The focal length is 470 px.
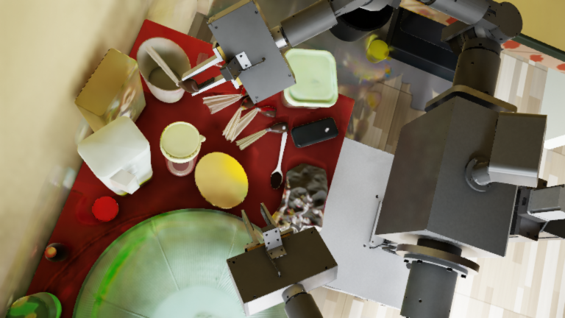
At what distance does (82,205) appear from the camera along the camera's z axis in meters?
1.09

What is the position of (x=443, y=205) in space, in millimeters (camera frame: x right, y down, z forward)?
(311, 89, 913)

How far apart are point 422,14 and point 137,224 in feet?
3.77

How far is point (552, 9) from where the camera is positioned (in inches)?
63.42

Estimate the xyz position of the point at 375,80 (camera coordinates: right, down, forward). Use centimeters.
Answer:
(43.9, -36.9, 223.4)

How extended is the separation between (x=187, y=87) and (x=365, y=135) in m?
1.46

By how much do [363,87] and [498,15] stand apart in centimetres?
116.3

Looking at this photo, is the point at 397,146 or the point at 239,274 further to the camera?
the point at 397,146

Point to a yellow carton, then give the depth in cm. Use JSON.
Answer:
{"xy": [111, 90], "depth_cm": 89.5}

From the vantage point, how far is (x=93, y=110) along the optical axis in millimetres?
881

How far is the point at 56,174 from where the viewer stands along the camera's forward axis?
37.63 inches

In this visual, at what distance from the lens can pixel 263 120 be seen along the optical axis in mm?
1226

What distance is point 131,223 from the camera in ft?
3.64

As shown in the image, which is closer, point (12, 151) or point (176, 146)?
point (12, 151)

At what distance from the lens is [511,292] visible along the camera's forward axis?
217.2 centimetres

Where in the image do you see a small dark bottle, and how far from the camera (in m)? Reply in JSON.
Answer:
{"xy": [54, 254], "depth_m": 0.979}

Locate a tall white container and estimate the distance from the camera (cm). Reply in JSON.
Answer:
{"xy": [119, 141], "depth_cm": 81.4}

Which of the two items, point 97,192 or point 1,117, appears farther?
point 97,192

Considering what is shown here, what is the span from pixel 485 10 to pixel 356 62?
4.020ft

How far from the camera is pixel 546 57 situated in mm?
1627
